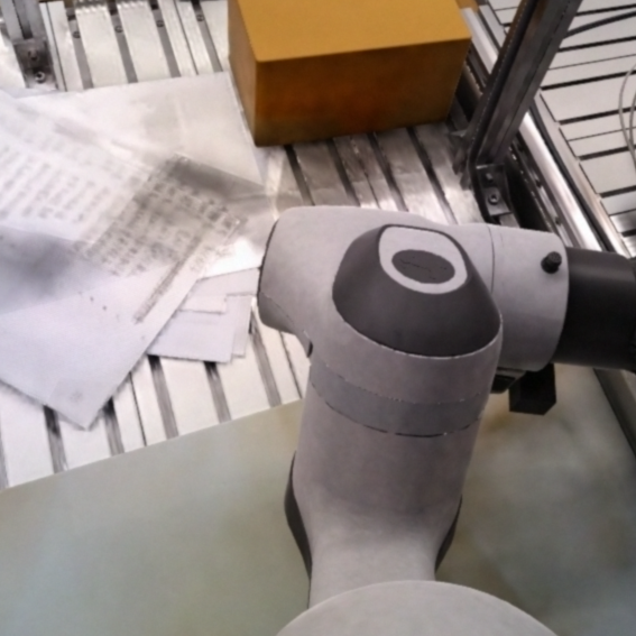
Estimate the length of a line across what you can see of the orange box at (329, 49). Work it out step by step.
Physical span ≈ 22.3 cm
Opposite edges: (227, 57), (472, 38)
Span in pixels = √((472 - 227)² + (57 - 38)²) = 246 px
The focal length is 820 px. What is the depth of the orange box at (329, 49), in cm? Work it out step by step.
Distance from the camera = focal length · physical span / span in pixels = 820 · 22.3 / 246 = 74.3 cm
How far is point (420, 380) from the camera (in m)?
0.38
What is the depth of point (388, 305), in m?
0.39
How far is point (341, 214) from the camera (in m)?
0.48
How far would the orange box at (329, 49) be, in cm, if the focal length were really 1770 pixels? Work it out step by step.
Distance from the camera = focal length · physical span / span in pixels = 1770 · 22.3 / 246 = 160.5 cm
